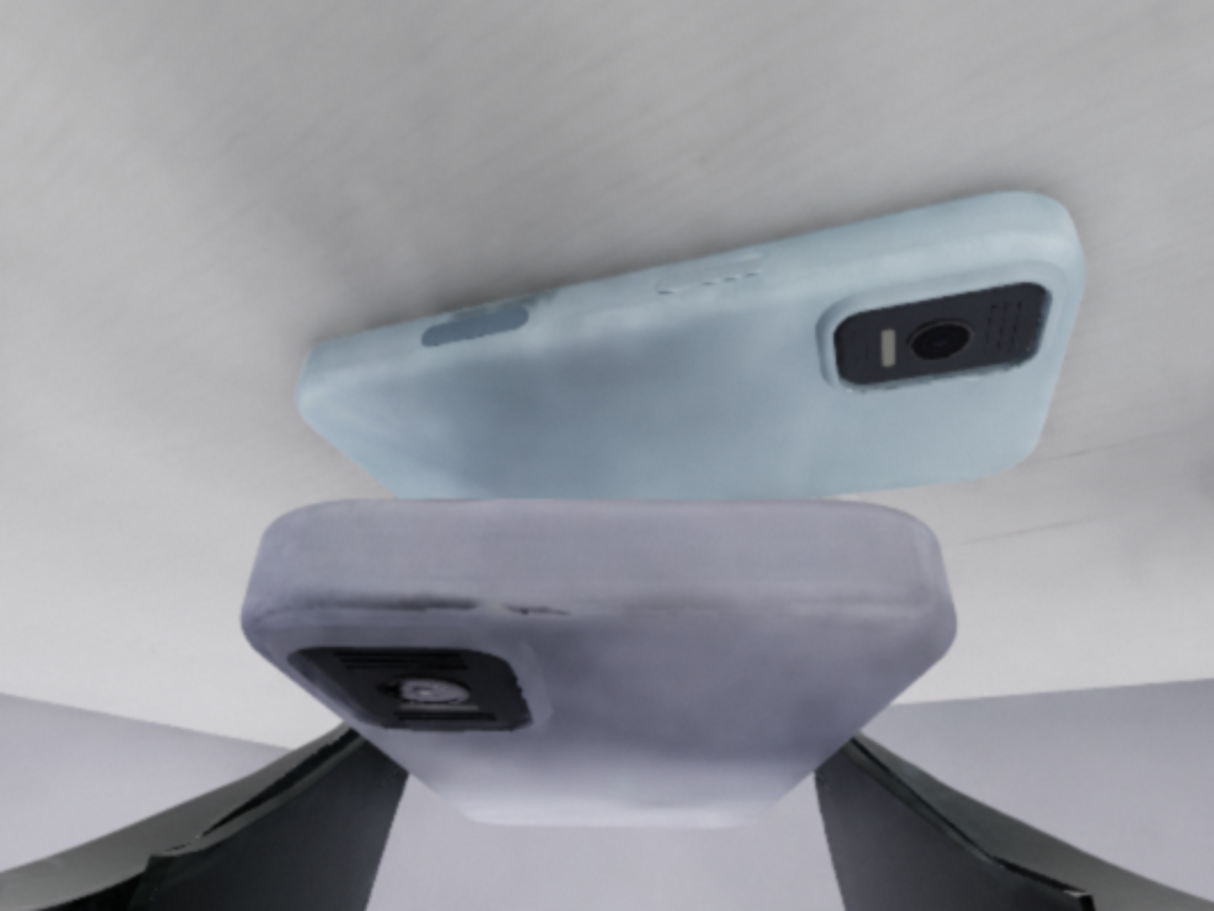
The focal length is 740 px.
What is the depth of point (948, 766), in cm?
45.3
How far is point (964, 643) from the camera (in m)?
0.317
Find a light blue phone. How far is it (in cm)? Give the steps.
Pixel: (604, 376)
Opposite edges: (367, 472), (1076, 314)
Span in the image = √((1076 − 367)² + (472 − 314)²) = 726 px
True span ≈ 14.8 cm
Depth = focal length × true span ÷ span in the image = 740 × 14.8 ÷ 726 = 15.1 cm
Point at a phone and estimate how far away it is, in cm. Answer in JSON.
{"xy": [468, 613], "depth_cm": 6.9}
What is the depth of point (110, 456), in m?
0.209
